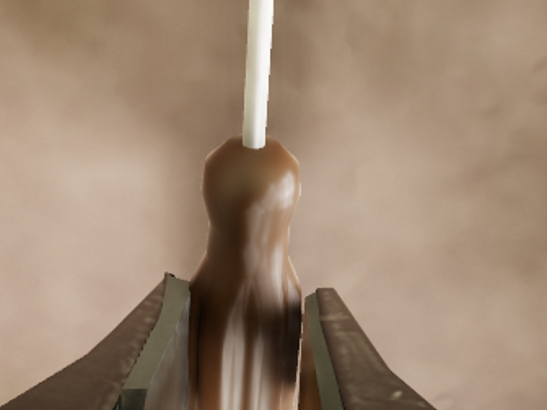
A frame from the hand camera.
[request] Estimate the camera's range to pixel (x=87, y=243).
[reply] 179 mm
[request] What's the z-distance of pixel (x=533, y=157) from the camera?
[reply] 170 mm
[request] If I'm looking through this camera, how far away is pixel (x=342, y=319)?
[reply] 127 mm
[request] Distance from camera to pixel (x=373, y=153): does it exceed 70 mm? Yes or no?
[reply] yes
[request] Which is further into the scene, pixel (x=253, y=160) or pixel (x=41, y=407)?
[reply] pixel (x=253, y=160)
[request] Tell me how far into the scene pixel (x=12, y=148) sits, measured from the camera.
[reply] 169 mm
